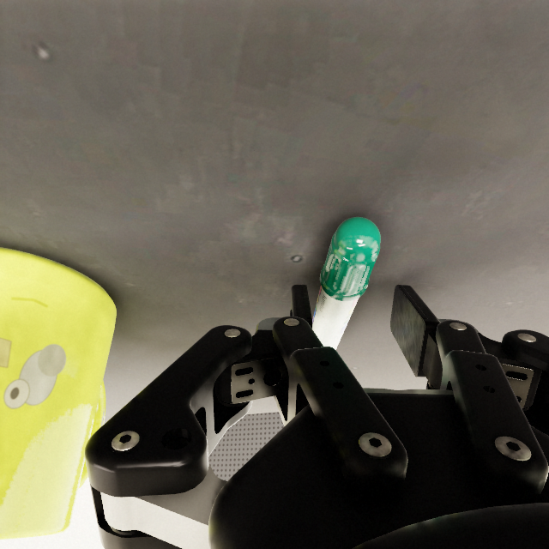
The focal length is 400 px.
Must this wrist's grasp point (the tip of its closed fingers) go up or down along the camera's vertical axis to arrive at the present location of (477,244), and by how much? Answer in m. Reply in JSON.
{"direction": "up", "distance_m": 0.024}

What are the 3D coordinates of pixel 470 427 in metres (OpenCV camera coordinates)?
(0.039, 0.031, 0.080)

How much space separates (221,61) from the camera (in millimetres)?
88

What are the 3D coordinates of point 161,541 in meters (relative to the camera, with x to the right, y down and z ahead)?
(-0.023, 0.054, 0.081)

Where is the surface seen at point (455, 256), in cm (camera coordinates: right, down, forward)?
(7.1, -0.7, 15.7)

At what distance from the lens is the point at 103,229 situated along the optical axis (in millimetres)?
144

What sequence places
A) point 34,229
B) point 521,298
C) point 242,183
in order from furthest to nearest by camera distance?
point 521,298, point 34,229, point 242,183

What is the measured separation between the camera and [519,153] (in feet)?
0.361

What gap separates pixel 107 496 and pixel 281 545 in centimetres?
3.7

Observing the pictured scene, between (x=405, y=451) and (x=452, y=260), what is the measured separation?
0.106 m

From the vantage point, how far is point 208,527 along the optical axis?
2.75 inches

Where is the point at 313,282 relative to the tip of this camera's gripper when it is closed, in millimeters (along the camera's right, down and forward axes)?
(-15, -9, 3)

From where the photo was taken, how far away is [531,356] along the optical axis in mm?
114

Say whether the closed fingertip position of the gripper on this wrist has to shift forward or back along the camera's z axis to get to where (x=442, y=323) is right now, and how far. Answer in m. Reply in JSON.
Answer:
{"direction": "back", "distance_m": 0.046}

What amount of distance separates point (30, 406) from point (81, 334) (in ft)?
0.106

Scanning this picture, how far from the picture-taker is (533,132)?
0.341 feet

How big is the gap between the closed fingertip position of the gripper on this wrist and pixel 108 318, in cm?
10.8

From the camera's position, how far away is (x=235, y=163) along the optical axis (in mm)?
115

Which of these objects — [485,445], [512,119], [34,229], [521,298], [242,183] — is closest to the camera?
[485,445]

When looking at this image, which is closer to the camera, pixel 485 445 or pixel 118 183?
pixel 485 445

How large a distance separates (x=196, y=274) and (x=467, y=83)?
12.0cm

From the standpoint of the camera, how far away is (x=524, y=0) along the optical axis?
0.077m

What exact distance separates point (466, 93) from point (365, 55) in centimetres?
2.7

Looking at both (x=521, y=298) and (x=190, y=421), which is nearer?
(x=190, y=421)

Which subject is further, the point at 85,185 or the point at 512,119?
the point at 85,185

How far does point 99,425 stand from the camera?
0.222 metres

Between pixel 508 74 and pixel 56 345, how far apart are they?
164mm
